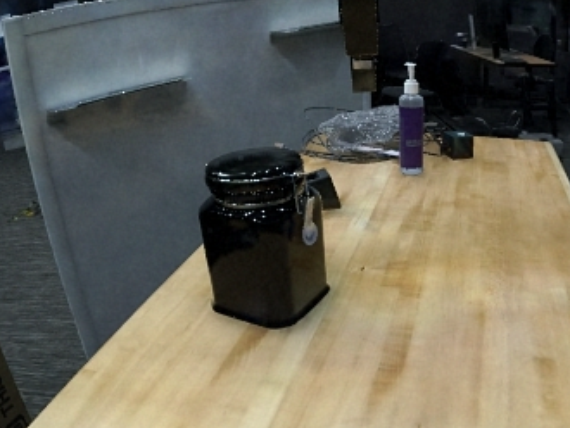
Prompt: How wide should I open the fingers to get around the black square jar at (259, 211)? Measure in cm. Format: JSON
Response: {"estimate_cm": 13.4}

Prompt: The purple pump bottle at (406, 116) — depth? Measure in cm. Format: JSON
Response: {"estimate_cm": 96.2}

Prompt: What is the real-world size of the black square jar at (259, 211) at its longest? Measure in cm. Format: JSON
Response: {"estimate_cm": 20.1}

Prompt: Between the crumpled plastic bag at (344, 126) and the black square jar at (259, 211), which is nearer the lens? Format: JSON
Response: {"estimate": "black square jar"}

